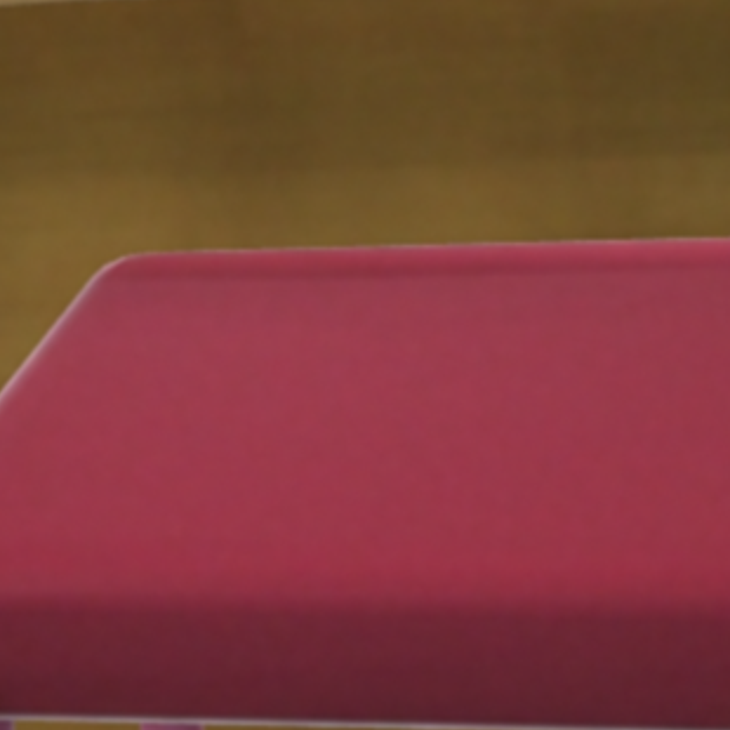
Q: I'd like to know the distance between the point at x=3, y=651 and the point at x=337, y=31. Measure in centimeters.
A: 46.2
Q: I'd like to know the distance between the point at x=490, y=681 and the red stool at pixel x=443, y=523. Measure in centimeters.
A: 4.0
Q: I'd like to know the distance between the point at x=27, y=679 and the point at x=361, y=194. Measure in centimeters.
A: 45.8
